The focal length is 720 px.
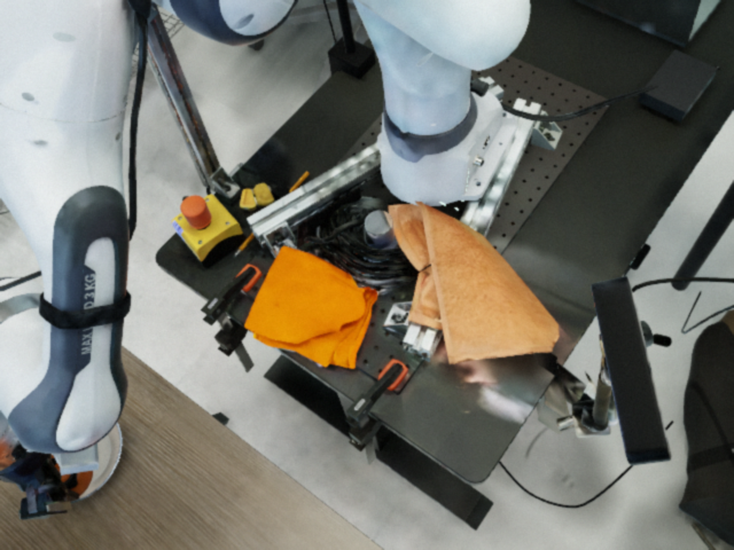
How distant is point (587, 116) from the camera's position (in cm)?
117.0

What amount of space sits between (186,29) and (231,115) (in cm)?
41.9

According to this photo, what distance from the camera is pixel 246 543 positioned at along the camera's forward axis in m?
0.91

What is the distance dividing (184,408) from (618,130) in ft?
2.62

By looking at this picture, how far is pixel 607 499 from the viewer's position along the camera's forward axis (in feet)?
5.08

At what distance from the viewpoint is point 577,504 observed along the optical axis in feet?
5.08

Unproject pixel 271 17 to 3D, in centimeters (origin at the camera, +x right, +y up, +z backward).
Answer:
(-6.7, 18.1, -50.7)

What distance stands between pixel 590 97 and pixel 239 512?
0.84 meters

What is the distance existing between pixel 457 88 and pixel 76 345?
531 millimetres

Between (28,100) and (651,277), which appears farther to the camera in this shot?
(651,277)

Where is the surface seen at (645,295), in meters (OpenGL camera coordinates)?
(0.680, -0.049, -1.767)

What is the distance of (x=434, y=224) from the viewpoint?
1.01m

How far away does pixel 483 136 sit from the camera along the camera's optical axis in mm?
1012

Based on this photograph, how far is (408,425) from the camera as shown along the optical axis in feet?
3.15

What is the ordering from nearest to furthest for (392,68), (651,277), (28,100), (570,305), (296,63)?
(28,100)
(392,68)
(570,305)
(651,277)
(296,63)

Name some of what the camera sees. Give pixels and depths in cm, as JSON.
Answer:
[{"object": "gray cylinder", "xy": [376, 229], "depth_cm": 101.4}, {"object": "coiled black cable", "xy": [353, 240], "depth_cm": 102.9}, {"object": "clamp", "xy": [213, 307], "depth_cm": 102.0}, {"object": "orange cloth", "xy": [313, 327], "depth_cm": 101.4}, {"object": "yellow emergency stop box", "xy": [203, 234], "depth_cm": 106.6}, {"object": "large orange towel", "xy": [482, 327], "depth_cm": 94.3}]

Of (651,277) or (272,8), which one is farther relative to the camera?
(651,277)

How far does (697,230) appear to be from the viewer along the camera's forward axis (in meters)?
1.84
